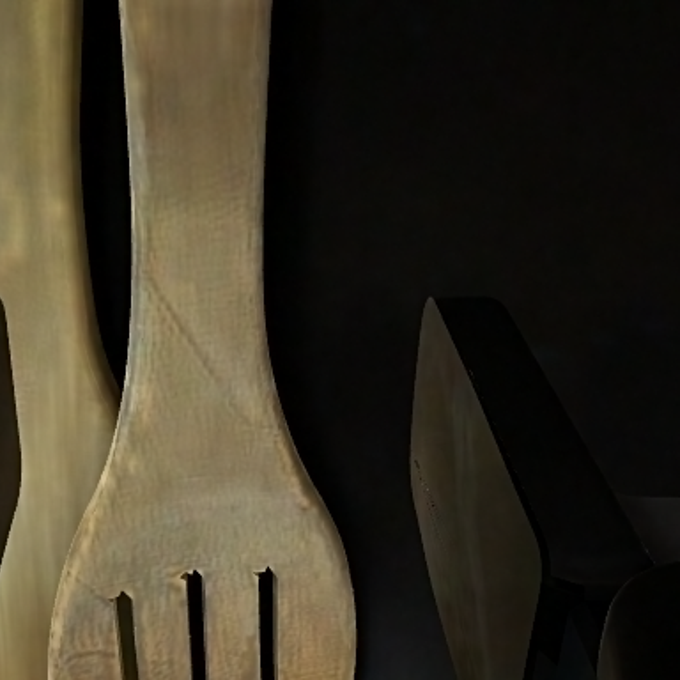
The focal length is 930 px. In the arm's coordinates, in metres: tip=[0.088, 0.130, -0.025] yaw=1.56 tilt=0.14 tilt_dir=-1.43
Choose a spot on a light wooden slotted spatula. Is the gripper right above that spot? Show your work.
Light wooden slotted spatula: at (188, 470)
Spot straight below the gripper: (271, 179)
Error right in the picture ≈ -0.011 m
Error up in the picture ≈ -0.044 m
Picture right, in the arm's axes = (cos(yaw), sin(yaw)) = (cos(1.56), sin(1.56)) = (0.011, 1.000)
Picture up, in the arm's axes = (-sin(yaw), cos(yaw)) = (-1.000, 0.011)
Move = error right × picture right + error up × picture up = -0.011 × (0.011, 1.000) + (-0.044) × (-1.000, 0.011) = (0.044, -0.011) m
Target = tip + move = (0.088, 0.130) + (0.044, -0.011) = (0.132, 0.119) m
Length of the move = √(0.044² + (-0.011)²) = 0.045 m
Lined up (within 0.02 m)? 0.045 ≥ 0.02, so no
